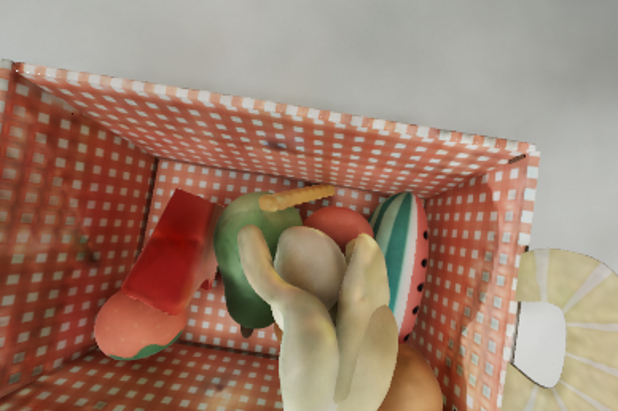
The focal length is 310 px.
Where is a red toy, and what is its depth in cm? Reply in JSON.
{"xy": [180, 225], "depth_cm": 18.0}
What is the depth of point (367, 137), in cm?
16.0
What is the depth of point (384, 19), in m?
0.26
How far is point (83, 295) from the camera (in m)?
0.20
